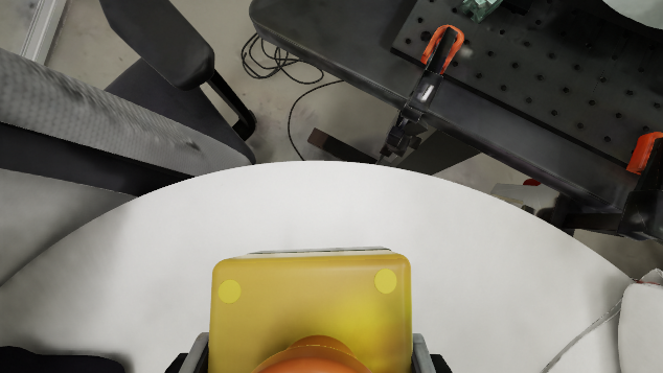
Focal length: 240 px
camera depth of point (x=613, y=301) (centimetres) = 22
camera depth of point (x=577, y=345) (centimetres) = 22
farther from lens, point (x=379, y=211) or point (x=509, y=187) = point (x=509, y=187)
